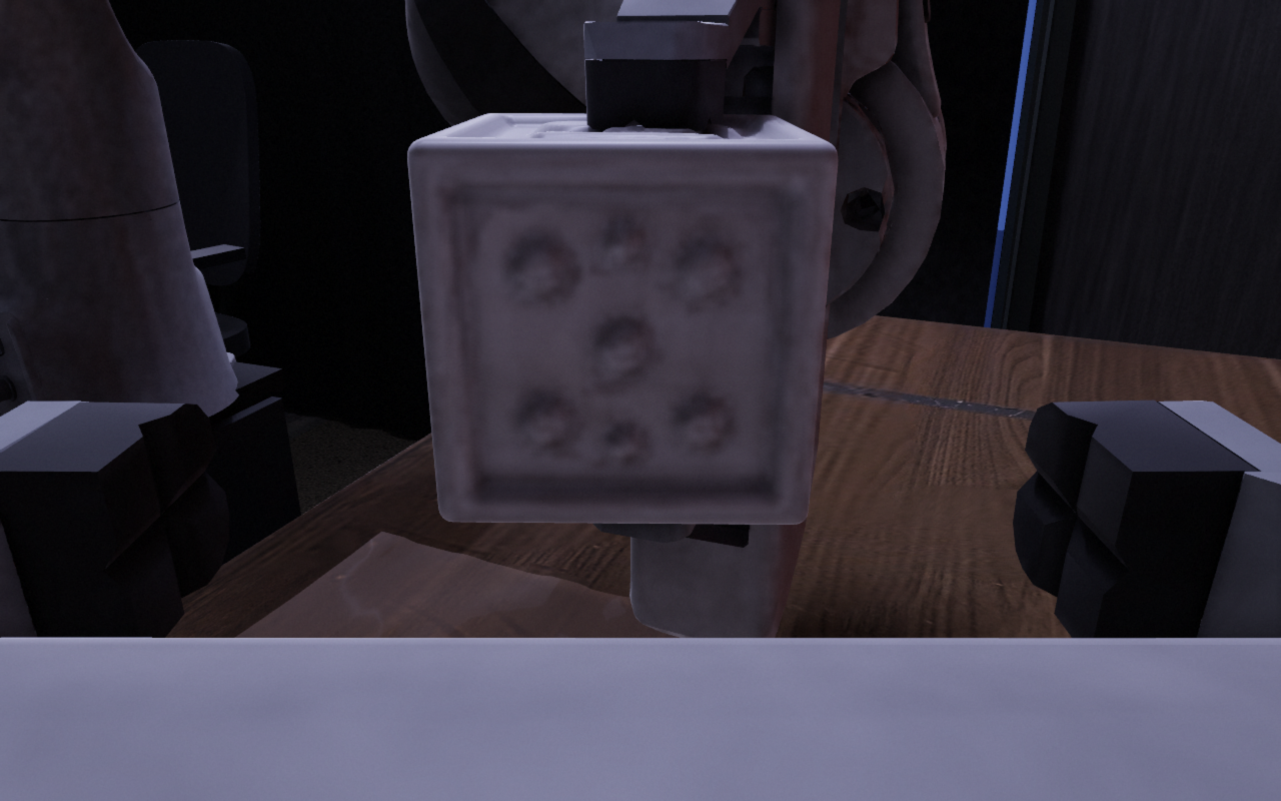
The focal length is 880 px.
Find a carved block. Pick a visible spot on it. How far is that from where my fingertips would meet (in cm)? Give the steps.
Where the fingertips would meet: pixel (621, 465), depth ≈ 8.7 cm
Carved block: pixel (677, 357), depth ≈ 11.6 cm
Ahead = object depth − fingertip depth = 11.6 − 8.7 = 2.9 cm
Right of the fingertips ≈ 0.7 cm
Down from the fingertips ≈ -1.2 cm
Straight-line distance = √(ahead² + right² + down²) = √(2.9² + 0.7² + (-1.2)²) = 3.2 cm
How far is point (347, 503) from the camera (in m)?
0.513
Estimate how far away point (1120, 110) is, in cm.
171.7
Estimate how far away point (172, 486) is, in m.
0.078
